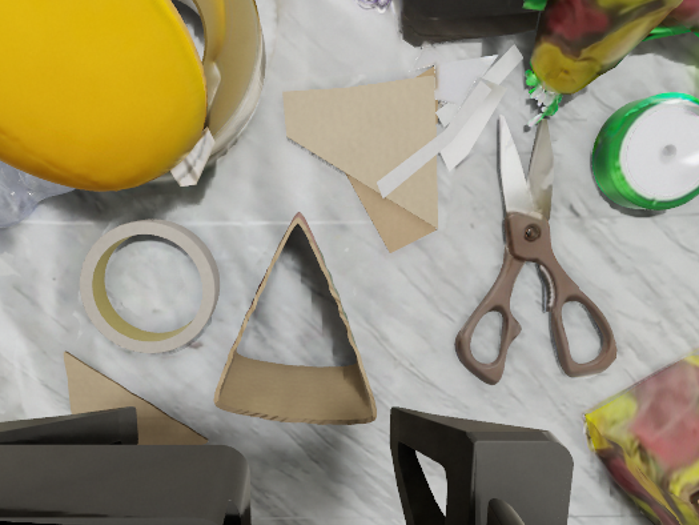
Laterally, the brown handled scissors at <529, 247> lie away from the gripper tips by 17.7 cm to the right.
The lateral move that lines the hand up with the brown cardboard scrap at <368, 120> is 5.9 cm to the right.
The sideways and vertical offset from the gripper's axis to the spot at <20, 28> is 11.6 cm to the left and 15.4 cm up.
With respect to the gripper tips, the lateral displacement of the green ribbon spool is 25.3 cm to the right.
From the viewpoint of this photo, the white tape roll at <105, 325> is 35.2 cm away.
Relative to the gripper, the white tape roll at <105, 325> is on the left.
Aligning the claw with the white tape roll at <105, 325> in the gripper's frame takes 12.6 cm to the left and 1.5 cm down.
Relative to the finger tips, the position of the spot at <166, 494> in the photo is lower.
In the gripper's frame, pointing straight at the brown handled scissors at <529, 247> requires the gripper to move up.
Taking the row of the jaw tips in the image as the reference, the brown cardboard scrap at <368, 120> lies above it.
